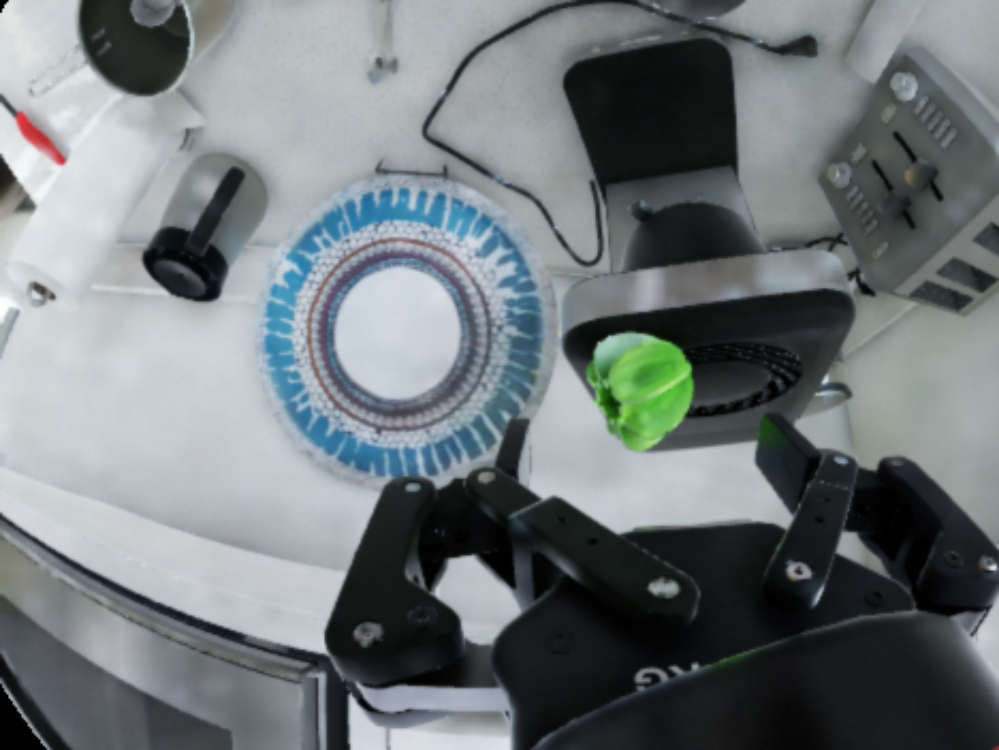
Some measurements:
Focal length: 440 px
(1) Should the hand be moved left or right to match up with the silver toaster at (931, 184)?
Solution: right
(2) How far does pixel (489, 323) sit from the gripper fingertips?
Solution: about 42.3cm
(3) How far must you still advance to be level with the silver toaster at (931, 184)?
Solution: about 20.1cm
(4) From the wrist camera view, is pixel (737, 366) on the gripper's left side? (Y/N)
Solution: N
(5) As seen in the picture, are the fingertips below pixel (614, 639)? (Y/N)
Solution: N
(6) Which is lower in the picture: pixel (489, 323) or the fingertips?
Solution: the fingertips
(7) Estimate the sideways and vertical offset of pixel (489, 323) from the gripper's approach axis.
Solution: 12.9cm left / 4.8cm down
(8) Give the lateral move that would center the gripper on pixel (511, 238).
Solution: 10.2cm left
